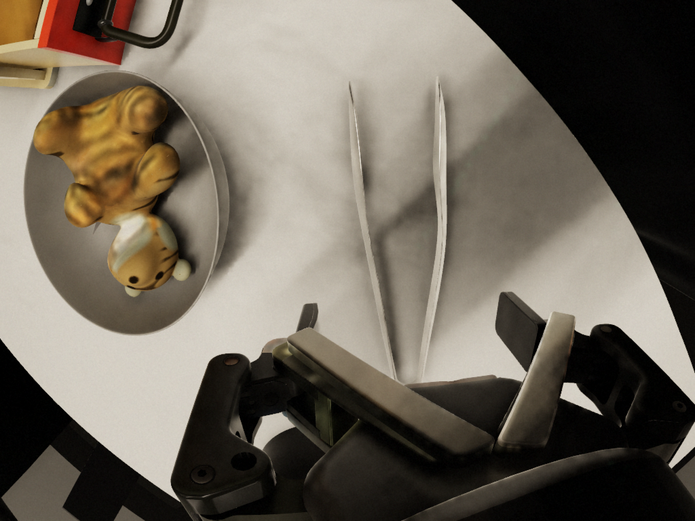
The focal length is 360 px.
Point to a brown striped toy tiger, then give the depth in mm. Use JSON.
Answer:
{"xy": [143, 260], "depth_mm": 196}

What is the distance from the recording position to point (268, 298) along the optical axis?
10.30 inches

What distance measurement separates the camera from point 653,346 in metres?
0.26

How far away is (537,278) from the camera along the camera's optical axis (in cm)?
24.4

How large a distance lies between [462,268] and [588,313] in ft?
0.42

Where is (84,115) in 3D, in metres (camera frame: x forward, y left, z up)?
(0.169, 0.166, 0.092)

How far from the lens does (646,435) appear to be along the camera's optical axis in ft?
0.22

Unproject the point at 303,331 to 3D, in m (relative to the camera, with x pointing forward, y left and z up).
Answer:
(0.113, 0.014, -0.023)

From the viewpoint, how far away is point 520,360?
13.7 centimetres

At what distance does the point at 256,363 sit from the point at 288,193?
0.475 feet

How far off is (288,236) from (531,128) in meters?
0.19

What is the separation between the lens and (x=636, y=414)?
0.229ft

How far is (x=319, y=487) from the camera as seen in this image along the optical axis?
65 millimetres

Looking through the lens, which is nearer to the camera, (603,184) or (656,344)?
(603,184)

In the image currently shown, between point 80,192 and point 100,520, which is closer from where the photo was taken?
point 80,192

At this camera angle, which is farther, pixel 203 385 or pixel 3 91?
pixel 3 91

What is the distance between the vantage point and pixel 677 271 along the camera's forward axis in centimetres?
27.2

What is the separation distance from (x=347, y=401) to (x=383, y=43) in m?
0.21
